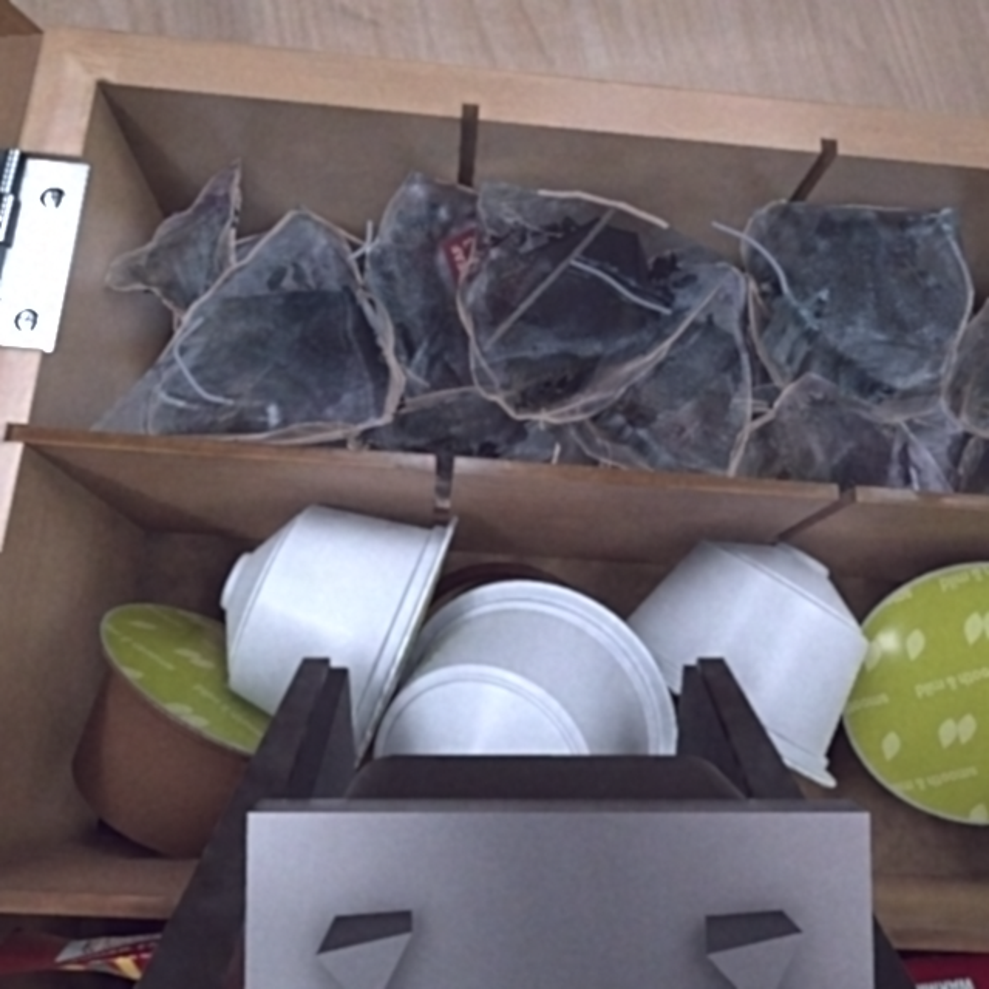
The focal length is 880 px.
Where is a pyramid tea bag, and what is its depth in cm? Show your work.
Location: (550, 320)
Edge pixels: (559, 421), (613, 201)
Span in pixels = √((613 − 559)² + (421 − 201)²) = 227 px
Physical span ≈ 4.4 cm
Depth = focal length × physical span ÷ span in pixels = 880 × 4.4 ÷ 227 = 17.1 cm
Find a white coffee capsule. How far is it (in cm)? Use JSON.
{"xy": [300, 594], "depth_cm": 15.0}
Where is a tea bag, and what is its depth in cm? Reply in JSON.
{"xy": [867, 263], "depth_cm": 17.8}
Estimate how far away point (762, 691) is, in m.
0.157
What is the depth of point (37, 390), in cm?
14.6
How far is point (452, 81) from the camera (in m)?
0.167
